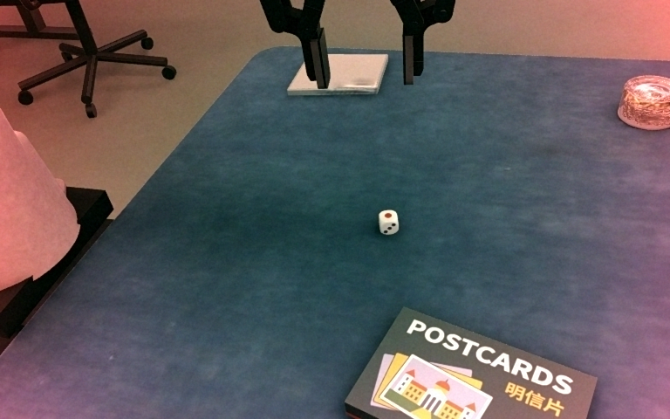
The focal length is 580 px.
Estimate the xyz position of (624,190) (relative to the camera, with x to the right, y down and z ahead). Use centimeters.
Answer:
(27.9, -1.8, 55.5)

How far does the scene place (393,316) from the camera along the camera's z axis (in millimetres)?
467

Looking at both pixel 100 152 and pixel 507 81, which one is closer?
pixel 507 81

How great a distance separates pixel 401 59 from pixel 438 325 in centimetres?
47.3

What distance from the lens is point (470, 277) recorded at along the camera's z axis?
0.491m

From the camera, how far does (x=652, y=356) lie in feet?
1.368

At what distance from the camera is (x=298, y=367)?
17.28 inches

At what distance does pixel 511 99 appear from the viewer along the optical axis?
69.9cm

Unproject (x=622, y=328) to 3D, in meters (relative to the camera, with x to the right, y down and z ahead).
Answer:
(0.219, 0.091, 0.437)

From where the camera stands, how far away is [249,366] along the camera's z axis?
0.444 meters

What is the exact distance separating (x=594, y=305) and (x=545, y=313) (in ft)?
0.130

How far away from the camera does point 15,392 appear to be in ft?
1.467

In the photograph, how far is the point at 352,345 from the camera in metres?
0.450

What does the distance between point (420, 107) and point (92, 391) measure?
1.550ft

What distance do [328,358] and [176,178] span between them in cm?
30.2

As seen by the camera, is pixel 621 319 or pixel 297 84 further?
pixel 297 84

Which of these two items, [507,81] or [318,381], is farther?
[507,81]
